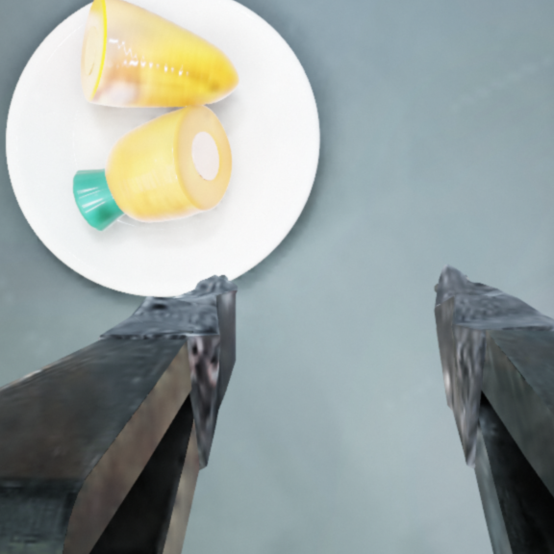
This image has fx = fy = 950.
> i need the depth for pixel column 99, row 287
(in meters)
About 0.315 m.
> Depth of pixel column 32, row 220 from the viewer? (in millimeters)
About 303 mm.
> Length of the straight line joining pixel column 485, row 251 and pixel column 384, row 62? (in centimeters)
About 7.1 cm.
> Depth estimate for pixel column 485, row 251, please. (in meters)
About 0.307 m.
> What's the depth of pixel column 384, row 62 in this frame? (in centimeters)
About 30.8 cm.
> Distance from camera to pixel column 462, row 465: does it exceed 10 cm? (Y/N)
Y.
